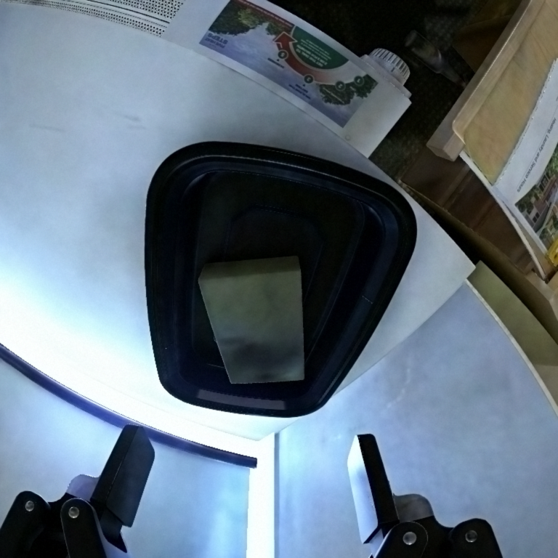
Aligning the claw with the surface at (113, 245) in the gripper's own frame takes 0.12 metres to the left and 0.05 metres up.
Aligning the claw with the surface at (288, 437) in the gripper's own frame takes 0.03 metres to the right and 0.22 metres down.
The off-center distance of the surface at (366, 339) from the gripper centerline is 0.07 metres to the right.
